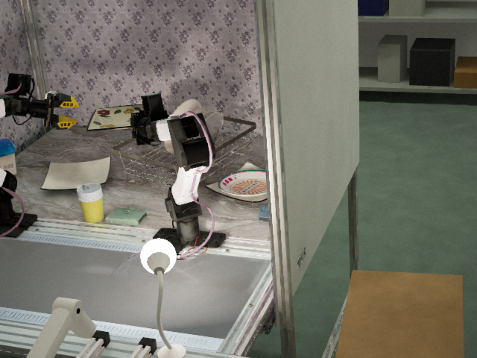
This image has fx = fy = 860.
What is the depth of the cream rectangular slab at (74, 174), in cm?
286.2
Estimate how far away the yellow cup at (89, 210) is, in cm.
253.7
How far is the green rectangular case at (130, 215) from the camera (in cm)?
260.3
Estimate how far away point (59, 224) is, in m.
2.581
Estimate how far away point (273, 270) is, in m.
2.078
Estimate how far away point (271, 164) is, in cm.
194.9
